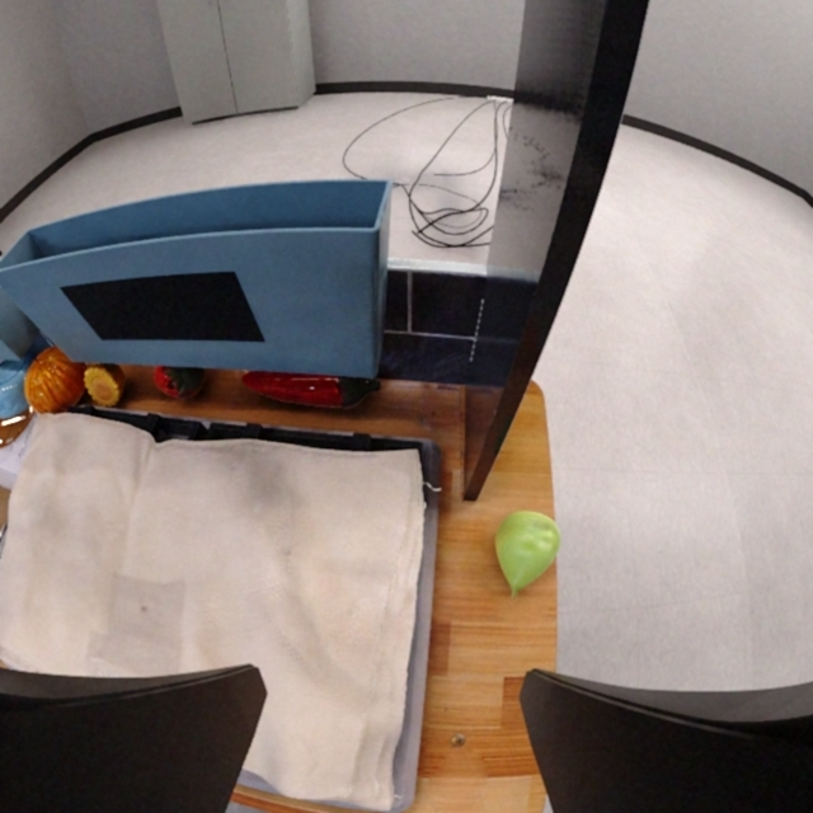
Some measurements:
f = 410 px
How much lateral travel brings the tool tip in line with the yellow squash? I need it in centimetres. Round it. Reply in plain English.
Should be 23 cm to the left.
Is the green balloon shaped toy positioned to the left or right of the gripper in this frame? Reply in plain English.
The green balloon shaped toy? right.
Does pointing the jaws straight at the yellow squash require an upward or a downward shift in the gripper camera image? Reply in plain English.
Move the hand up.
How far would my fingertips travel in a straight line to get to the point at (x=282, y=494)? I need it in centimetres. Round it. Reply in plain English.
The point at (x=282, y=494) is 14 cm away.
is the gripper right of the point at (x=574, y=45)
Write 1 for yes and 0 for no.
0
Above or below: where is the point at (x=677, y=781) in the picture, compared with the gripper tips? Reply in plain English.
In the picture, the point at (x=677, y=781) is below the gripper tips.
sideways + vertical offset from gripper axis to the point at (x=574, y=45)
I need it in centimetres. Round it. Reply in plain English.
Move 4 cm to the right and 14 cm up.
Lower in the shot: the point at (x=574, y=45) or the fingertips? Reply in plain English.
The fingertips are lower in the shot.
